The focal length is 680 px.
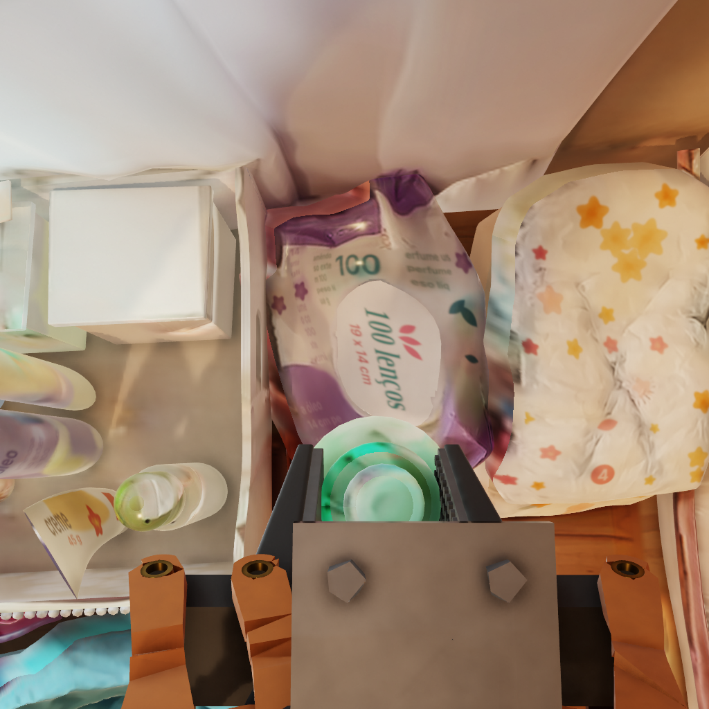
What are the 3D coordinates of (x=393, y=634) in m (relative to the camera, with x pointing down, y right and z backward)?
(0.028, 0.004, -0.069)

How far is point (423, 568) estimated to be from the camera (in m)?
0.070

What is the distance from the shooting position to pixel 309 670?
2.69 inches

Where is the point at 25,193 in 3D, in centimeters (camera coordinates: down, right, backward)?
(-9.2, -18.8, -39.0)

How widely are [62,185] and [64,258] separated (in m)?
0.042

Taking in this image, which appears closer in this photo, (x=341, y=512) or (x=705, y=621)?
(x=341, y=512)

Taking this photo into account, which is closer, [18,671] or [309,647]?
[309,647]

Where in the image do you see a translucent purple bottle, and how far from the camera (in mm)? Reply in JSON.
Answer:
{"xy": [37, 446], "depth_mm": 366}

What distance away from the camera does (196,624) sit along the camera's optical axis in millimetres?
126

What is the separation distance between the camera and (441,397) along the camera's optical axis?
427 millimetres

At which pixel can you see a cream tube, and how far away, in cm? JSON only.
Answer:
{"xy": [93, 511], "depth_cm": 40.2}

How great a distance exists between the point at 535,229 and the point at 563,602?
31.0cm

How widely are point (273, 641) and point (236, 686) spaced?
2.8 cm

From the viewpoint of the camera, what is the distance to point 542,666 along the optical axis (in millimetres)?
68

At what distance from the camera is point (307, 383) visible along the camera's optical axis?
447mm

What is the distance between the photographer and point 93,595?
1.163 ft

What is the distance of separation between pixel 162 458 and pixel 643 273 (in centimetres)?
32.8

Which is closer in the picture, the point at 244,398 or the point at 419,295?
the point at 244,398

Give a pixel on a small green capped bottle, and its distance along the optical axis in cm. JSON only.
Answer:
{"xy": [197, 483], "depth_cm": 38.0}

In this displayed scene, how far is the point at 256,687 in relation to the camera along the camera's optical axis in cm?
10.0
